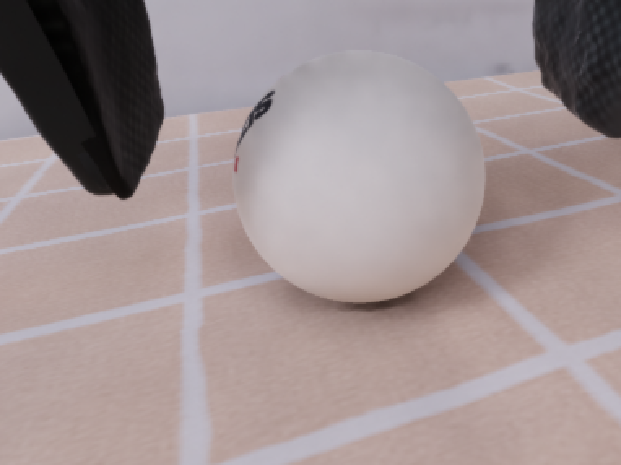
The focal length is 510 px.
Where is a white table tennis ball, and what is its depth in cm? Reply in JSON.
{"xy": [407, 182], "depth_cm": 6.6}
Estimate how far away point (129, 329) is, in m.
0.083
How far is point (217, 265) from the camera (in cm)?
10.0
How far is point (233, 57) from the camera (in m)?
0.232
